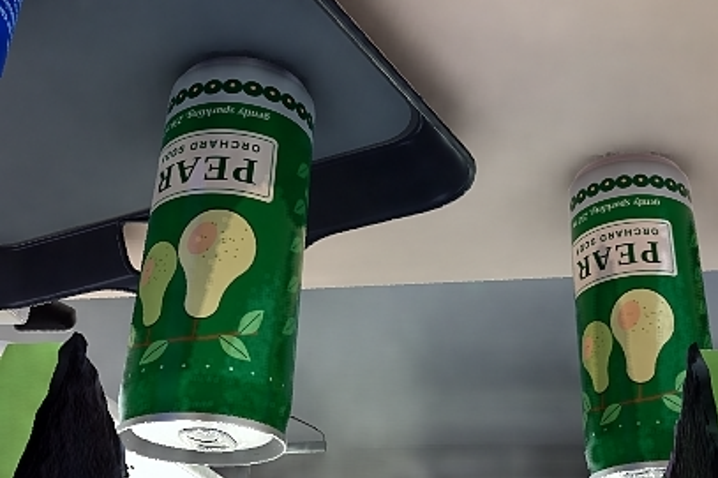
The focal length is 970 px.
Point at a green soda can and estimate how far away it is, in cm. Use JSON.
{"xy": [187, 373], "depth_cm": 27.8}
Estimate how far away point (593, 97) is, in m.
0.367
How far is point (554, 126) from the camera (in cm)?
38.4
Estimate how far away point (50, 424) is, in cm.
9.2
